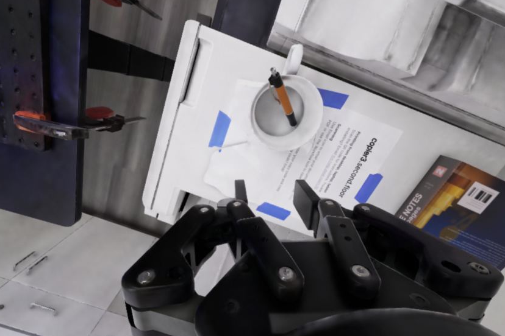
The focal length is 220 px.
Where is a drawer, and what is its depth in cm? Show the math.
Position in the image: (22, 310)
Endpoints: (30, 332), (43, 291)
Size in pixels = √((43 - 30)² + (332 - 291)²) = 43 px
True size ≈ 17.8 cm
Distance from the camera = focal length × true size / size in pixels = 220 × 17.8 / 43 = 91.1 cm
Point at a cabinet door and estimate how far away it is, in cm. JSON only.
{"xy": [99, 265], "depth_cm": 121.6}
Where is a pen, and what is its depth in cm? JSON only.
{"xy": [287, 108], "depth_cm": 29.2}
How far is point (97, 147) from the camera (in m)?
1.454
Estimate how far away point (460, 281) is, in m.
0.076
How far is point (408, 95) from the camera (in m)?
0.342
